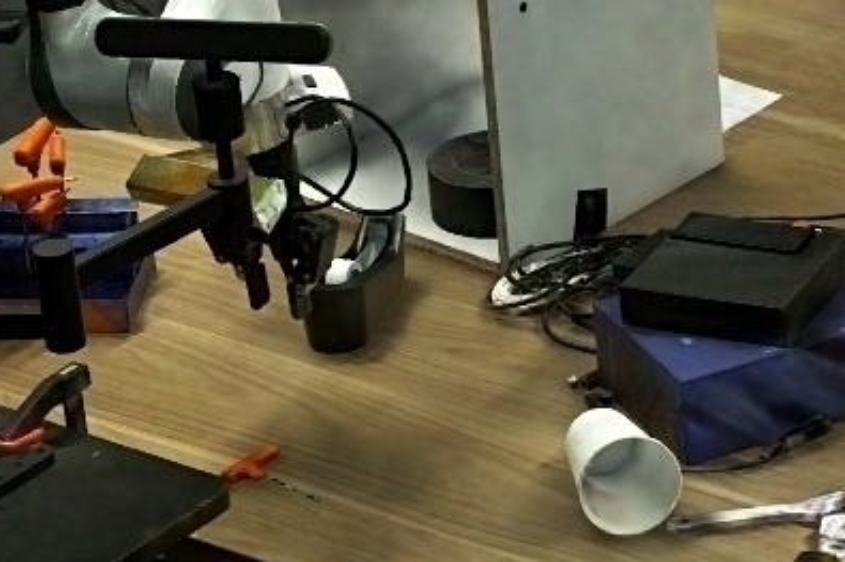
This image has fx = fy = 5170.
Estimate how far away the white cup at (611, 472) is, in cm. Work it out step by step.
Real size ~ 8.5 cm
Opposite edges: (575, 482), (674, 457)
Size in pixels = sqrt((674 - 575)**2 + (482 - 457)**2) = 102 px
Distance from the camera = focal length * real size / size in pixels = 5170 * 8.5 / 102 = 430.8 cm
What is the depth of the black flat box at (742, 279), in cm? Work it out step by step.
Real size ~ 19.5 cm
Opposite edges: (614, 269), (842, 288)
Size in pixels = sqrt((842 - 614)**2 + (288 - 269)**2) = 229 px
Distance from the camera = focal length * real size / size in pixels = 5170 * 19.5 / 229 = 440.2 cm
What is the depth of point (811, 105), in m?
4.89
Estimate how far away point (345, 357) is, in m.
4.54
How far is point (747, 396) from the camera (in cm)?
430.3
